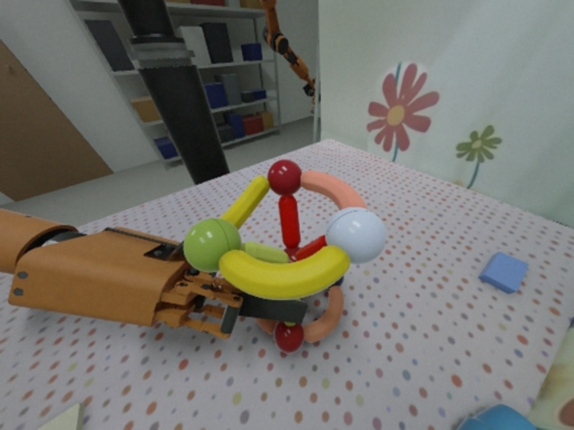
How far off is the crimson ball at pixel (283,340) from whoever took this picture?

It's about 17.4 cm away.

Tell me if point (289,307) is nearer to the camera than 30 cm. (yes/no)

Yes.

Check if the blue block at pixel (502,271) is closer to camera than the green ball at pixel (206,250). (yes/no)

No.

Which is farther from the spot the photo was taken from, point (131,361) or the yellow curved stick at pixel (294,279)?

Point (131,361) is further.

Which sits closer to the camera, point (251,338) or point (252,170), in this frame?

point (251,338)

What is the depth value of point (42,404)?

About 17.2 cm from the camera.

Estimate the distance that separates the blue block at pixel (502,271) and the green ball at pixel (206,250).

About 38.0 cm.

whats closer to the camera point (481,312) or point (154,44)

Point (481,312) is nearer.

